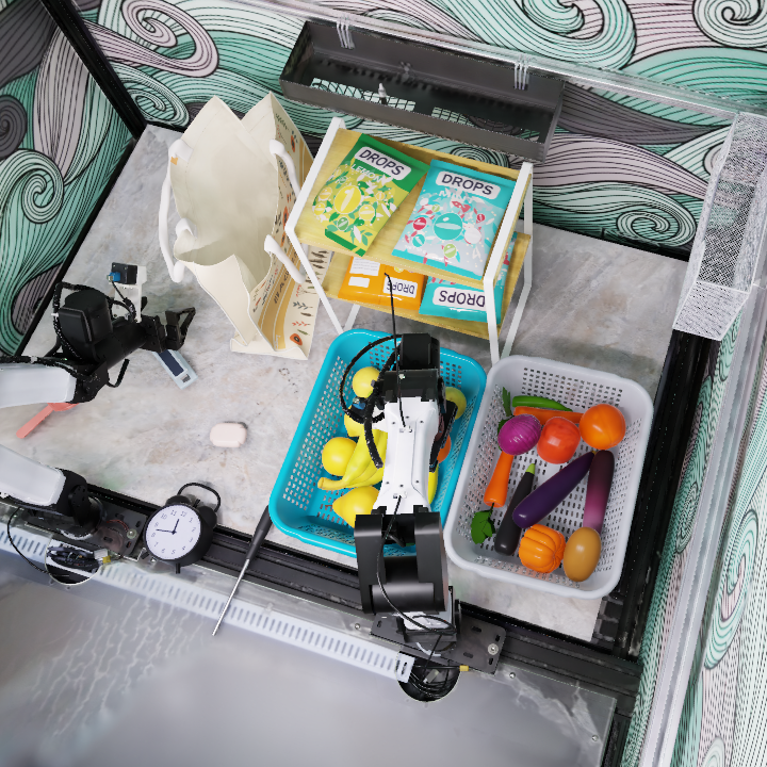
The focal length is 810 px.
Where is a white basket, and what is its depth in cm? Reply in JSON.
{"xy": [555, 582], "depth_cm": 119.3}
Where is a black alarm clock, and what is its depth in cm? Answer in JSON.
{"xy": [185, 534], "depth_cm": 127.7}
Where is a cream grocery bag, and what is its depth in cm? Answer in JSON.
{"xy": [253, 283], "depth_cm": 126.0}
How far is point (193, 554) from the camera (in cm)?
127.3
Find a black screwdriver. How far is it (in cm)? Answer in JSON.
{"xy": [266, 522], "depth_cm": 130.8}
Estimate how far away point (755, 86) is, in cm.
109.9
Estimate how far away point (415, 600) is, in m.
0.87
